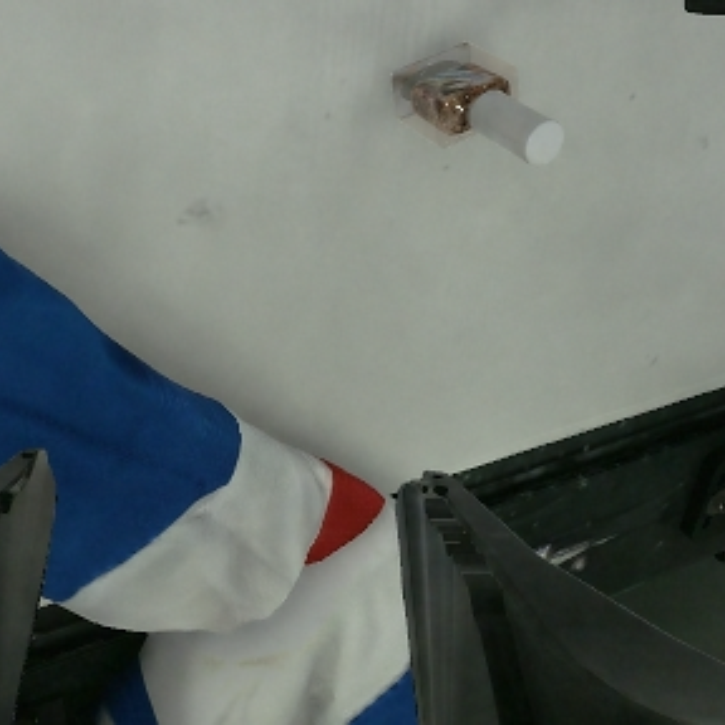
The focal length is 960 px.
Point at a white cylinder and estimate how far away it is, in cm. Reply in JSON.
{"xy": [537, 139], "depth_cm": 30.5}
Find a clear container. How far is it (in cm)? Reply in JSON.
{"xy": [441, 76], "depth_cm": 33.4}
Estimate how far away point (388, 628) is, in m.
0.43
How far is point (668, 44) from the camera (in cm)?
40.1
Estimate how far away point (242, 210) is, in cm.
34.9
